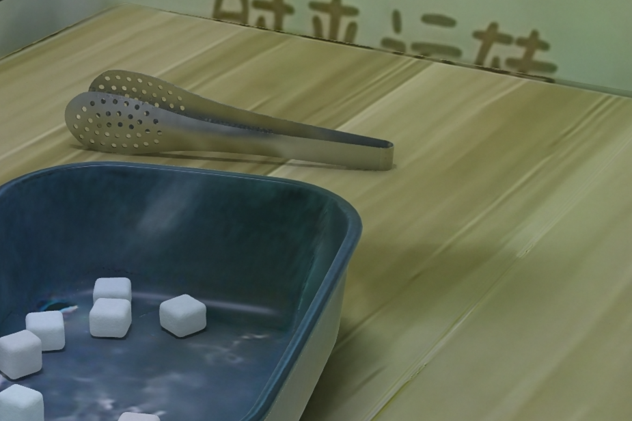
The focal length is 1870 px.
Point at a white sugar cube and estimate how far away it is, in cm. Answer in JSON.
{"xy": [24, 354], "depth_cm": 78.4}
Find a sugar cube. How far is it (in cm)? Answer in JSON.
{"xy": [193, 314], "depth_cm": 81.9}
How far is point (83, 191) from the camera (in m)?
0.848
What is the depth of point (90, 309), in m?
0.847
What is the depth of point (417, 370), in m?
0.799
